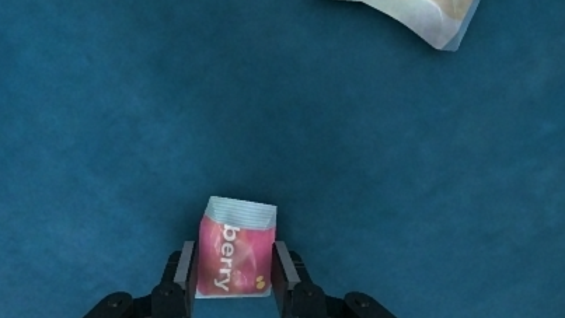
Along the optical axis, what's the offset from the pink wrapped candy @ (240, 258) to the point at (412, 35)?
A: 7.2 cm
B: 13.5 cm
C: 2.1 cm
D: 3.9 cm
C: 2.1 cm
Along the optical axis, what's the offset from the point at (129, 189) to the point at (363, 268)?
A: 1.9 cm
B: 0.5 cm
C: 0.9 cm
D: 4.0 cm
D: 4.0 cm
Along the optical axis, what's the offset from the point at (147, 146) to the point at (334, 163)?
A: 5.2 cm
B: 2.3 cm
C: 3.5 cm
B: 2.3 cm
Give the depth of the point at (184, 0) relative to the camera.
A: 18.9 cm
B: 8.7 cm
C: 27.9 cm
D: 12.8 cm
D: 12.8 cm
Estimate the real-world distance between the pink wrapped candy @ (240, 258) and the point at (363, 268).
A: 8.5 cm
B: 13.6 cm
C: 5.3 cm
A: 8.5 cm
